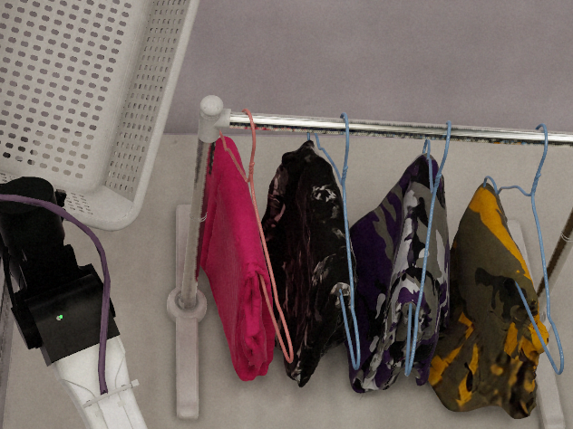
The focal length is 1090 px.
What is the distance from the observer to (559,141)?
1.28 metres

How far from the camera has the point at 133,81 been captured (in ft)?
4.25

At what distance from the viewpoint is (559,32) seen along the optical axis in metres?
1.67

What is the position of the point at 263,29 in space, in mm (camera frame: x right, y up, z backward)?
(-35, 279, -1636)

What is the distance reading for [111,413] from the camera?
3.187ft

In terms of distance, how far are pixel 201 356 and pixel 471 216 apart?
0.44m

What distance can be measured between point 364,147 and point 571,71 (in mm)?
360

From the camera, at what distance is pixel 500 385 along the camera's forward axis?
149.9 cm

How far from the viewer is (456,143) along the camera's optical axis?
1.86 metres

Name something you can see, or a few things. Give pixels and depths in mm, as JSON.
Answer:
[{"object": "white plastic basket", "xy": [118, 211], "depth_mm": 1234}, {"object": "blue hanger", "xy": [449, 122], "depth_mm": 1270}, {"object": "pink hanger", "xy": [286, 334], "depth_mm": 1262}]

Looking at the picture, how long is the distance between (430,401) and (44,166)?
28.39 inches

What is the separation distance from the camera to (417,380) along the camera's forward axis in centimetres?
155.0

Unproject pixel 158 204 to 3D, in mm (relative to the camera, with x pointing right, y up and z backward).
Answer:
(-205, 15, -1742)

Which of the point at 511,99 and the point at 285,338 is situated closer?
the point at 285,338

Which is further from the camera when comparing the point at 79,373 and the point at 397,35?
the point at 397,35

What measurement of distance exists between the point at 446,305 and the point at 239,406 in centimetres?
32.9

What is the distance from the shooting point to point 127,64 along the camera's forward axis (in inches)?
51.41

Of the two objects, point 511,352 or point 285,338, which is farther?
point 285,338
